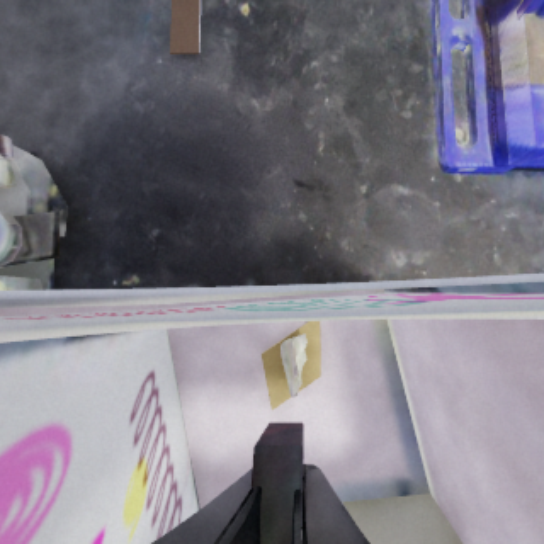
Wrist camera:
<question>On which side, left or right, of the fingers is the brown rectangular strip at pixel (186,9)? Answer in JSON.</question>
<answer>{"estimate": "left"}</answer>
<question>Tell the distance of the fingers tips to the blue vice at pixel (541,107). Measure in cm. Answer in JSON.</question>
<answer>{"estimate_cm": 20.1}</answer>
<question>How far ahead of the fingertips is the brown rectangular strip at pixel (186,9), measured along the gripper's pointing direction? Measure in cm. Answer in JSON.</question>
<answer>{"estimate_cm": 10.1}</answer>
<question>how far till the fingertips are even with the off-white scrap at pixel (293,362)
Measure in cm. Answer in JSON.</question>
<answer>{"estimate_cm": 5.8}</answer>
